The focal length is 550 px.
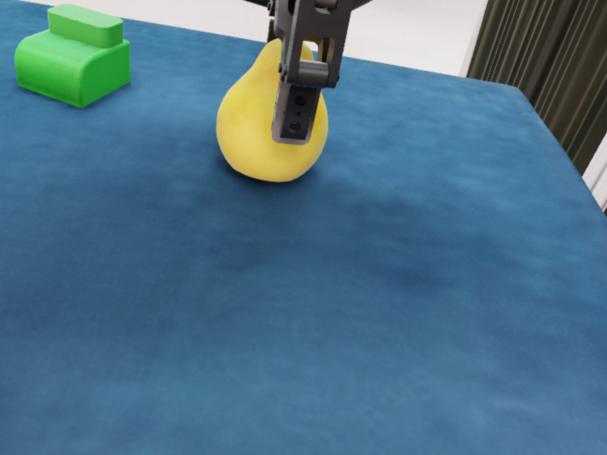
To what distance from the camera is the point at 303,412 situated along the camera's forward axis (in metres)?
0.236

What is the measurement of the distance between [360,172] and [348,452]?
0.211 metres

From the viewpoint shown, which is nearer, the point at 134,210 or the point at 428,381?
the point at 428,381

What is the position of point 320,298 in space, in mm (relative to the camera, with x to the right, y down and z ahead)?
(8, 37, 289)

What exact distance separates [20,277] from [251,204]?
138 millimetres

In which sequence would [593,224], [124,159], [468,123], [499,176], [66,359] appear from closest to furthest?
[66,359] < [124,159] < [593,224] < [499,176] < [468,123]

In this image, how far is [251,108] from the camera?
320mm

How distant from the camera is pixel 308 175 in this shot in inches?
14.86

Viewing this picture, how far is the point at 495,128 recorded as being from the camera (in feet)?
1.592

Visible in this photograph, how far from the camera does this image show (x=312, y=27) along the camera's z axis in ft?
0.803

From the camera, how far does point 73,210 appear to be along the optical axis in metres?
0.309

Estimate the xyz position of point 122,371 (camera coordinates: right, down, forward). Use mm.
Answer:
(-78, 62, 234)

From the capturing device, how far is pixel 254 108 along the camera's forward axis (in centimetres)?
32.0

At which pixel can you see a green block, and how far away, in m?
[60,60], 0.387 m

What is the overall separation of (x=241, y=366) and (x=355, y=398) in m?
0.051

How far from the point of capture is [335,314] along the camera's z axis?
0.925 ft

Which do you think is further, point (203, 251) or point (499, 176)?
point (499, 176)
